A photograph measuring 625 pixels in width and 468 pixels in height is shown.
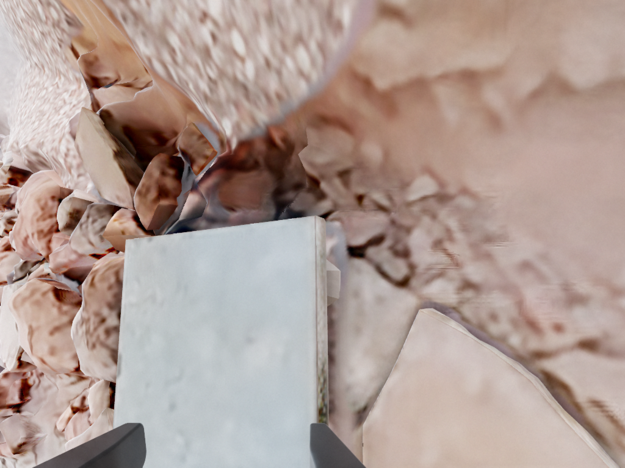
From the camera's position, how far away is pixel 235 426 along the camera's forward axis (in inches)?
5.97

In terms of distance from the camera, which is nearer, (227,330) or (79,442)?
(227,330)

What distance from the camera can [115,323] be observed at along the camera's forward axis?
0.670 ft

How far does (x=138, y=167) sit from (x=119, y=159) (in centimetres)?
1.1

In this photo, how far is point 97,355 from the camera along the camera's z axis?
0.20 metres

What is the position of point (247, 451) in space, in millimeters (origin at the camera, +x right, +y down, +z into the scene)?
(-22, 72, 147)

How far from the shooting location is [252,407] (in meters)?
0.15

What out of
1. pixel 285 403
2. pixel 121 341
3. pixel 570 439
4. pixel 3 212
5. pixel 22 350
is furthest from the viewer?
pixel 3 212

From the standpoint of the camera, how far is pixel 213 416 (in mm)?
158

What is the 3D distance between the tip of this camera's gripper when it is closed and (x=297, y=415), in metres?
0.03

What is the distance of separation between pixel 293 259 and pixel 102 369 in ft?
0.41

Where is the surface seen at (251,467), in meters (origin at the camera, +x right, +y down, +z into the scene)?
(-0.020, 0.077, 0.145)

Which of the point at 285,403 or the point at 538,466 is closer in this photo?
the point at 538,466

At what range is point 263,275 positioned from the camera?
0.505ft

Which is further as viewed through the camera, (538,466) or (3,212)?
(3,212)

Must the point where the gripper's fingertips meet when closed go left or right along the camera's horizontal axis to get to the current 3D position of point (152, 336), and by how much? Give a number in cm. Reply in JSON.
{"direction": "left", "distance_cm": 4.4}

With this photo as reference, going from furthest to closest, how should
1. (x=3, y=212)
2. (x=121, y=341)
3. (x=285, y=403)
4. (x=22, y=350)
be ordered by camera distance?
(x=3, y=212) → (x=22, y=350) → (x=121, y=341) → (x=285, y=403)

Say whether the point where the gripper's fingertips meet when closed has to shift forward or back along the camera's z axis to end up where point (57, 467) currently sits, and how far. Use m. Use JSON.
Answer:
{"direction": "back", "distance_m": 0.028}

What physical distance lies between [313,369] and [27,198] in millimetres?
252

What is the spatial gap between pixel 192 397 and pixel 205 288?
41 millimetres

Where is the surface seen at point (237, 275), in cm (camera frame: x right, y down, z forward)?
(-2.7, 1.5, 16.1)

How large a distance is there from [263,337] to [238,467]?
0.04 m

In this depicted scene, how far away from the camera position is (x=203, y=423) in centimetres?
16.0

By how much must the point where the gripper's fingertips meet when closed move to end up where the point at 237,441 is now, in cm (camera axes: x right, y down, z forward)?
(-0.4, 2.0, 3.9)

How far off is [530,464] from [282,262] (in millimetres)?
90

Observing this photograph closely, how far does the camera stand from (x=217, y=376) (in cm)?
15.9

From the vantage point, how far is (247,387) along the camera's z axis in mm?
151
